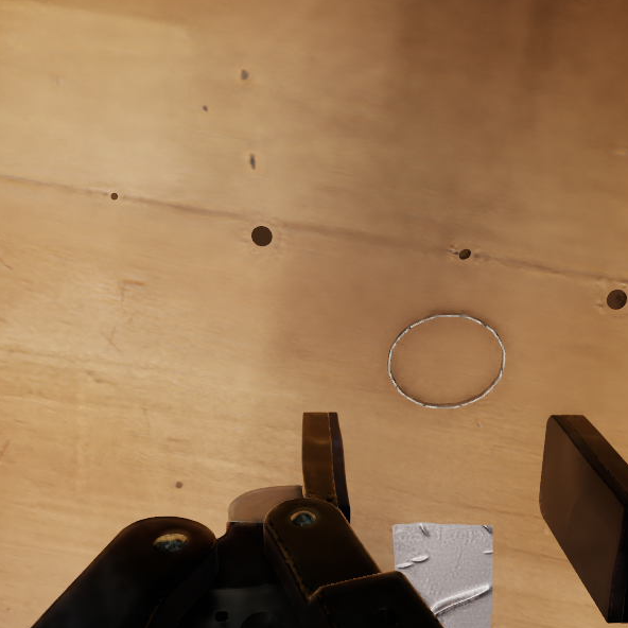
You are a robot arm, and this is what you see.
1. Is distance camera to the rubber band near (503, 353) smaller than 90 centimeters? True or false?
true
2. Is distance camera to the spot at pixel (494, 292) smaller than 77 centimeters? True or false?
true
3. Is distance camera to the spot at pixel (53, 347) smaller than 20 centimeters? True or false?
false
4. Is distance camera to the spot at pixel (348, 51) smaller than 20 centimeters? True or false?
false
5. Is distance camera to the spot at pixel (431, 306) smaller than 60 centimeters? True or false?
true
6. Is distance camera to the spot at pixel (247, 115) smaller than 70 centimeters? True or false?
true
